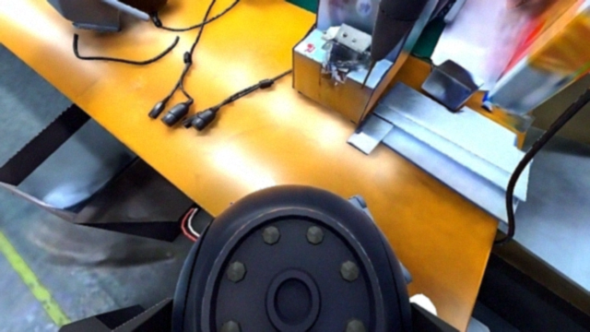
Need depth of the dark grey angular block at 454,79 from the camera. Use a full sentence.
From the viewpoint of this photo, the dark grey angular block at 454,79 is 316mm away.
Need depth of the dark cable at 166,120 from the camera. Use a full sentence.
From the viewpoint of this photo, the dark cable at 166,120 is 310mm away.
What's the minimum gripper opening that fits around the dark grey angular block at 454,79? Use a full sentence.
For the dark grey angular block at 454,79, the width is 66mm.
